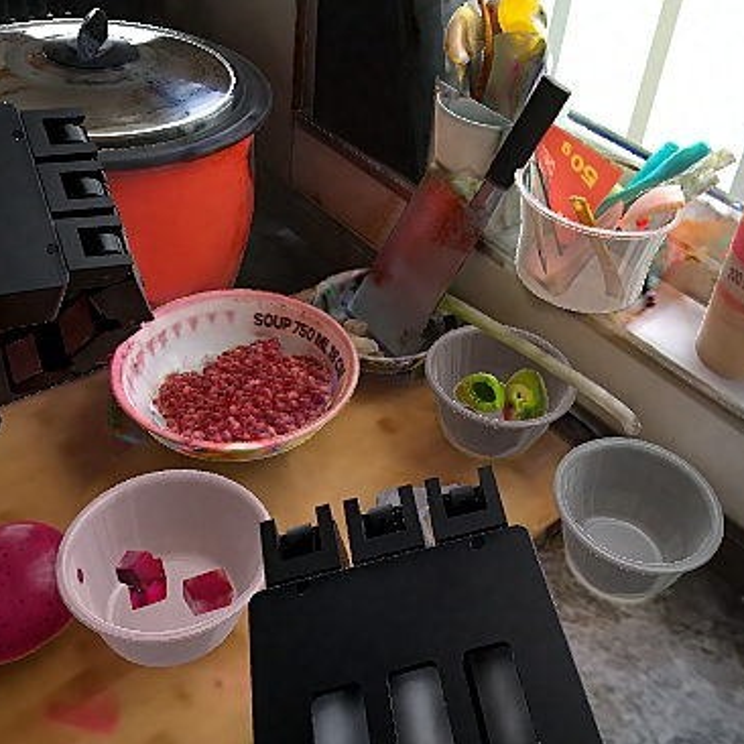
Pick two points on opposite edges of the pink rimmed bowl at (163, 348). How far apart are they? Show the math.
Actual span ≈ 18.0 cm
Edge pixels: (110, 375), (357, 375)
Apparent span = 357 − 110 = 247 px
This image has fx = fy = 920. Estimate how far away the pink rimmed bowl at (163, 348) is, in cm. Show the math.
Distance from the camera = focal length × actual span / apparent span = 920 × 18.0 / 247 = 67.0 cm
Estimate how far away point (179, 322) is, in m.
0.753
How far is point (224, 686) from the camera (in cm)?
55.4
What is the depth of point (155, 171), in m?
0.685
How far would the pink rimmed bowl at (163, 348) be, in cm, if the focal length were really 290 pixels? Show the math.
Distance from the camera = focal length × actual span / apparent span = 290 × 18.0 / 247 = 21.1 cm
